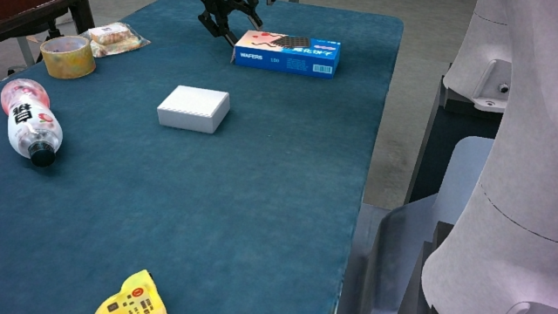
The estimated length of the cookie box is 0.222 meters.
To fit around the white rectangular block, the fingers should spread 0.110 meters.
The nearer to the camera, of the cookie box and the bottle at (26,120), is the bottle.
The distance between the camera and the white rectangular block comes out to 0.651 meters.
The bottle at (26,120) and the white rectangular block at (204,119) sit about 0.246 meters from each other.
